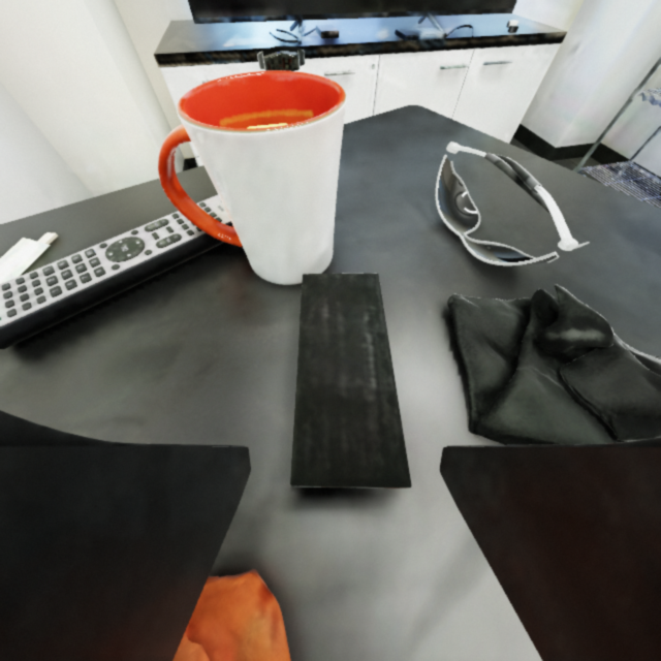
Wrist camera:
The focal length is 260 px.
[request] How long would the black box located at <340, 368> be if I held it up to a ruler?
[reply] 125 millimetres
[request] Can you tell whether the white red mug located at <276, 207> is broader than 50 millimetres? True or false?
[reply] true
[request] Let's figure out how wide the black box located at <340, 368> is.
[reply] 53 millimetres
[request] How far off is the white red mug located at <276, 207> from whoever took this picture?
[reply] 148 millimetres
